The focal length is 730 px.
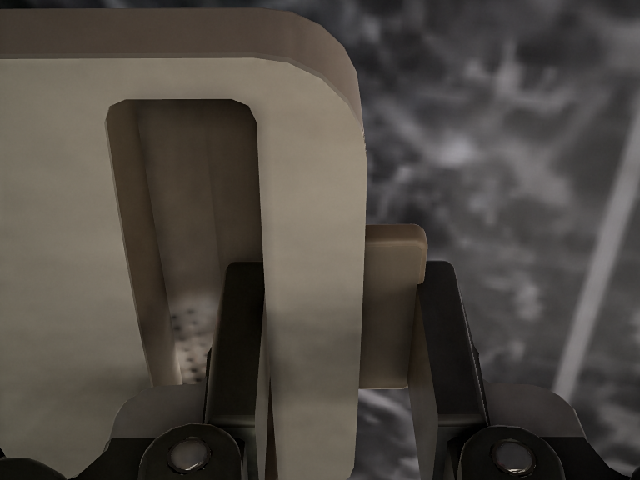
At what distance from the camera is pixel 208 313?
13.1 cm

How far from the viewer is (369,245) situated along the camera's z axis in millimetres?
110

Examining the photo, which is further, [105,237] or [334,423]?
[334,423]

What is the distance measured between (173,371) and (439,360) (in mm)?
55

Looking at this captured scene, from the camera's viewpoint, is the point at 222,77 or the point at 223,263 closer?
the point at 222,77

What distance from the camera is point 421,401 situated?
0.110 metres

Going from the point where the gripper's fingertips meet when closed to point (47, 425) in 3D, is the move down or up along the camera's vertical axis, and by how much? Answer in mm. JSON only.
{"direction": "down", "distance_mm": 20}

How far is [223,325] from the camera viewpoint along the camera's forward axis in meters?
0.107

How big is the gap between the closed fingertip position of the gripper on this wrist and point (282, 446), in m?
0.027

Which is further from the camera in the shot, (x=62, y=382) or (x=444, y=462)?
(x=62, y=382)

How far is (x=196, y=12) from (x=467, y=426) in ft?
0.219

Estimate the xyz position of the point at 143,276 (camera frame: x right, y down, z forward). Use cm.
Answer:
(-2.7, 0.6, 11.2)

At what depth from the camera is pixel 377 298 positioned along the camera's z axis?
117mm

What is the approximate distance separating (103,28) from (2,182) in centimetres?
2.4

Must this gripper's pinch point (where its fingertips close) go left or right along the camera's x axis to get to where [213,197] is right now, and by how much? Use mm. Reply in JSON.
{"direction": "left", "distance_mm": 20}

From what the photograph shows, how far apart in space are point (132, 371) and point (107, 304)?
0.014m

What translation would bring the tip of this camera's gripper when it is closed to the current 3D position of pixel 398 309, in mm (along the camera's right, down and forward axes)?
(9, -1, -10)

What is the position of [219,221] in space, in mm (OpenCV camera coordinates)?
(-16, -3, 119)

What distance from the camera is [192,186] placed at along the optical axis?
115 mm

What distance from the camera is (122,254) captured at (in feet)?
0.338

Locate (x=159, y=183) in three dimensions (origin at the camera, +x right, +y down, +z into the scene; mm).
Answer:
(-25, -9, 113)

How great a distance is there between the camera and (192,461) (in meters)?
0.083

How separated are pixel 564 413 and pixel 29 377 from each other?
8.2 cm

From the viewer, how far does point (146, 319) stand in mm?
115
